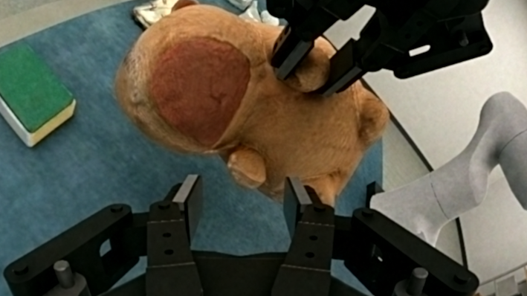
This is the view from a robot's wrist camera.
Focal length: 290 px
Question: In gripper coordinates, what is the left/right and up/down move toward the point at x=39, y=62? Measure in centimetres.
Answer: left: 22.8, up: 8.6

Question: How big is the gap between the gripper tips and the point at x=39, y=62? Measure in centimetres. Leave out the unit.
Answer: 27.4

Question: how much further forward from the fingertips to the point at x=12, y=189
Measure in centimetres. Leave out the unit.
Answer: 5.1

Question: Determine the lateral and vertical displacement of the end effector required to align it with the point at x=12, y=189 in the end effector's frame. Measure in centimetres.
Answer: left: 22.0, down: 3.3

